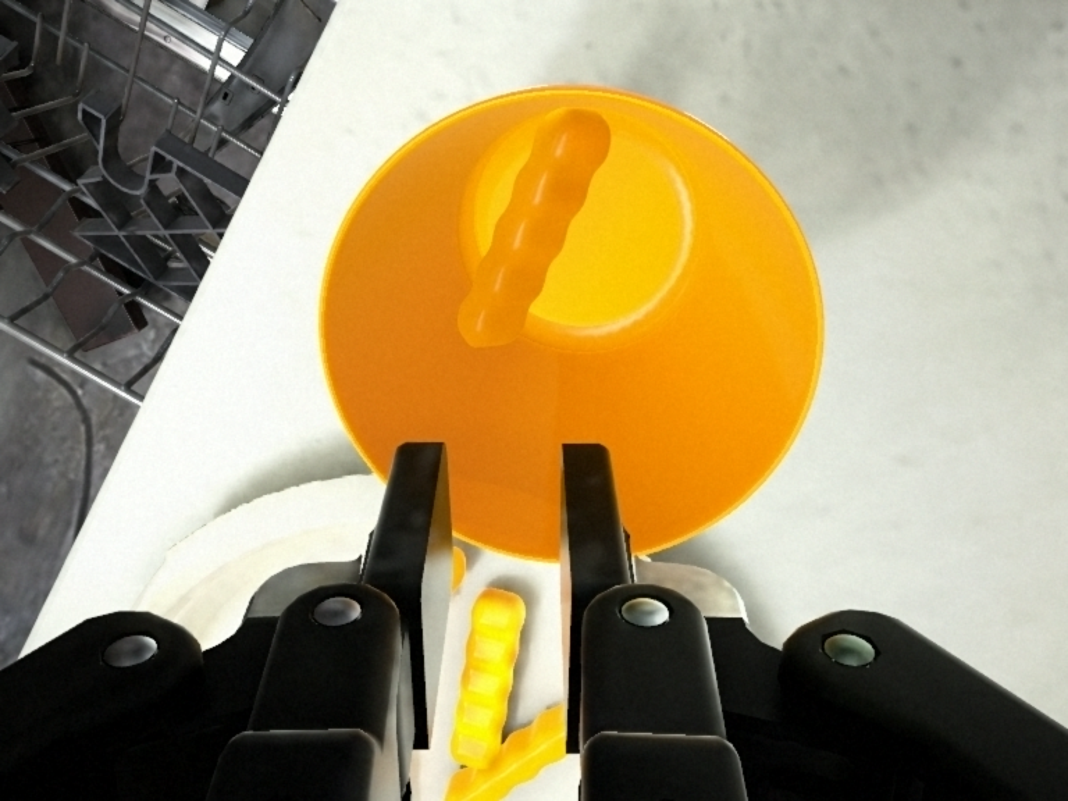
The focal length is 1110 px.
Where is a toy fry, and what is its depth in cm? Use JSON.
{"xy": [559, 162], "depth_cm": 19.3}
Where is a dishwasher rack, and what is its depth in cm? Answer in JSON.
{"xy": [282, 68], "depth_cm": 55.4}
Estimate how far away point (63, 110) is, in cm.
113.3
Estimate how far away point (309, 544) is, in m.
0.27
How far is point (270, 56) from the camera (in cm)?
55.2
